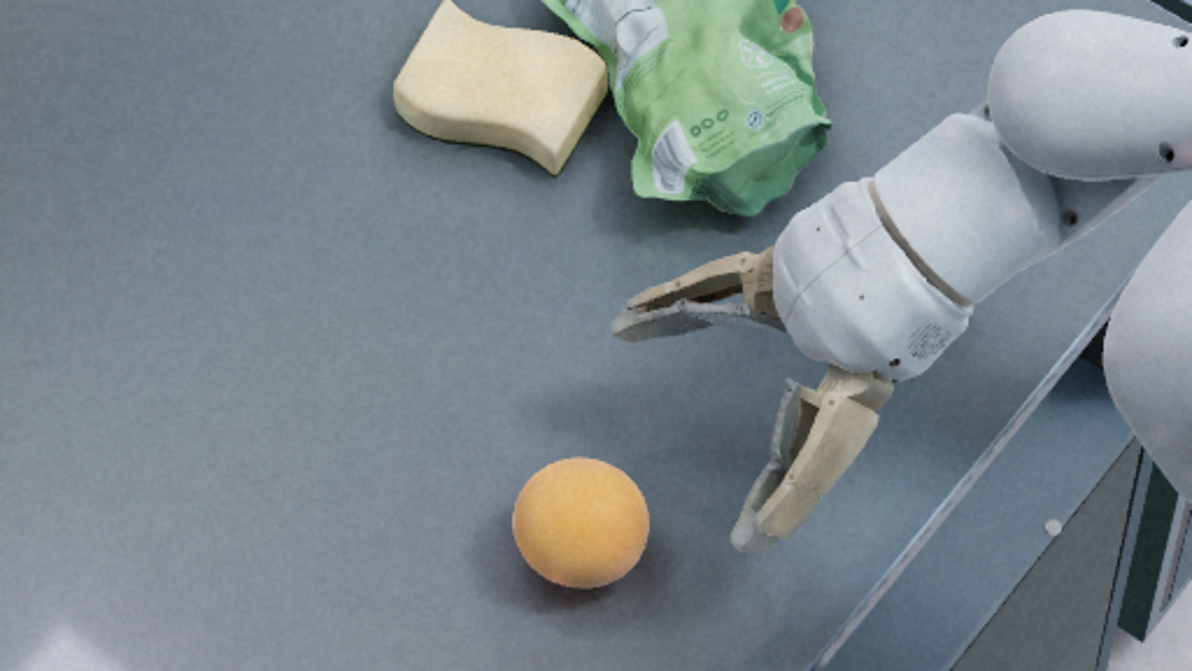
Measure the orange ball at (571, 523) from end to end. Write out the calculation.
Actual size ≈ 7.0 cm
Endpoints: (512, 523), (649, 523)
Size in pixels = 649 − 512 = 137 px
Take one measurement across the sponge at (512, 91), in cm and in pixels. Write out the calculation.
Actual size ≈ 11.1 cm
Endpoints: (407, 58), (595, 118)
Size in pixels = √((595 − 407)² + (118 − 58)²) = 197 px
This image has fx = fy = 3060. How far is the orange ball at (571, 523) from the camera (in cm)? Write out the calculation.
Distance = focal length × actual size / size in pixels = 3060 × 7.0 / 137 = 156.4 cm
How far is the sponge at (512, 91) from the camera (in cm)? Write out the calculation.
Distance = focal length × actual size / size in pixels = 3060 × 11.1 / 197 = 172.4 cm
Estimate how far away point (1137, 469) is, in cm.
206.7
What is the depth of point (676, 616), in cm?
157.9
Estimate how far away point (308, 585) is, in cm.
160.0
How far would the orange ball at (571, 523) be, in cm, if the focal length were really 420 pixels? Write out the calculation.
Distance = focal length × actual size / size in pixels = 420 × 7.0 / 137 = 21.5 cm
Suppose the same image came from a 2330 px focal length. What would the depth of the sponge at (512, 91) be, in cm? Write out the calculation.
Distance = focal length × actual size / size in pixels = 2330 × 11.1 / 197 = 131.3 cm
